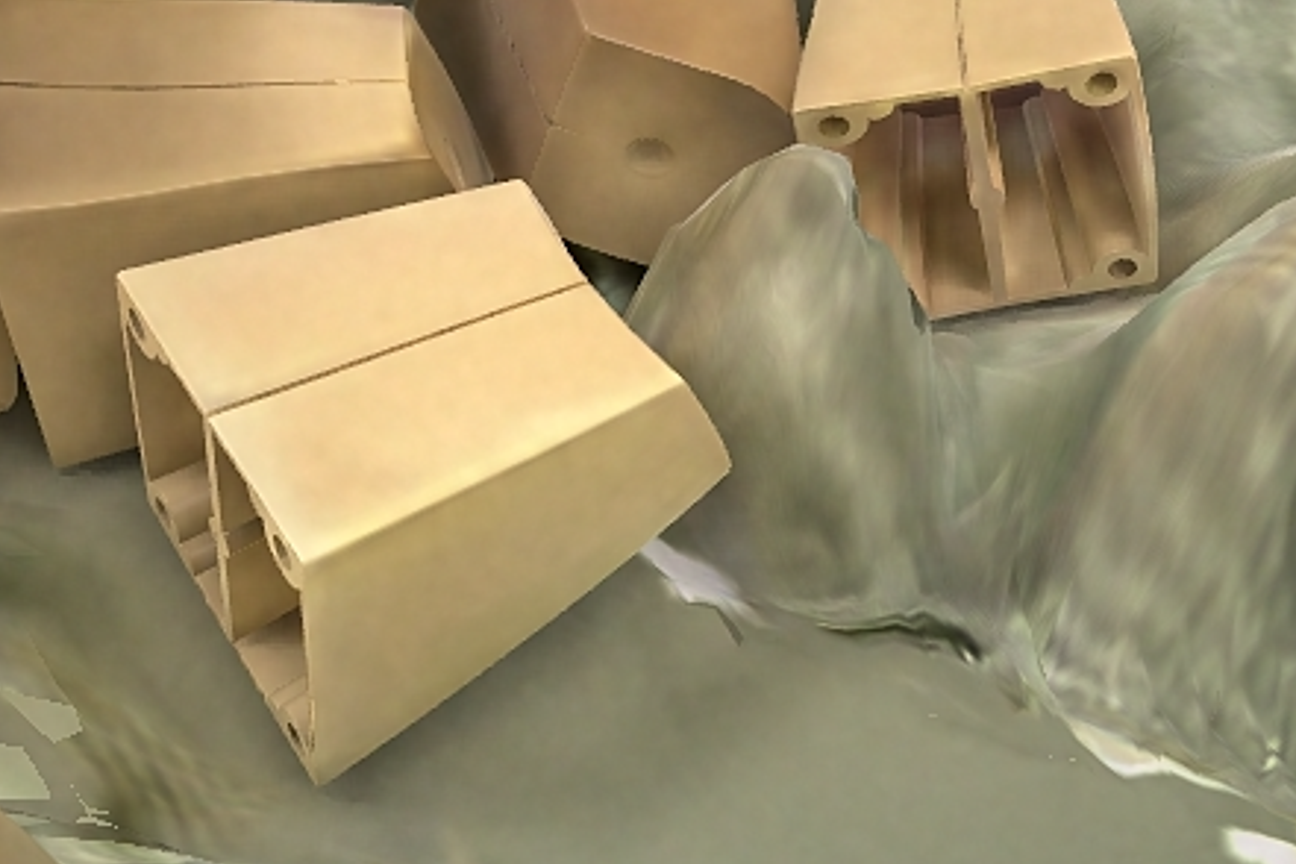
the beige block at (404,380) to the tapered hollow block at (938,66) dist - 105 millimetres.
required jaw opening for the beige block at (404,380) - 74 millimetres.
